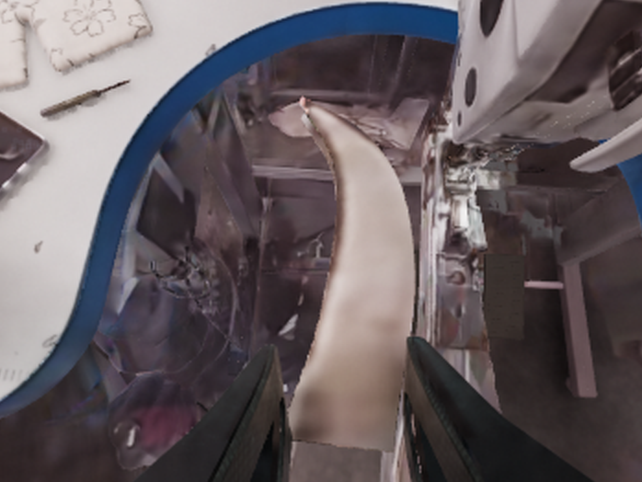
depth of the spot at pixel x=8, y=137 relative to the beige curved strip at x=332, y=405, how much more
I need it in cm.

about 24.1 cm

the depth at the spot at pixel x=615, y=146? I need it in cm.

about 11.6 cm

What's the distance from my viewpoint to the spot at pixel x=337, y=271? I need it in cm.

about 10.6 cm

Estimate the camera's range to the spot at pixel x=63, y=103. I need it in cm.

about 35.0 cm

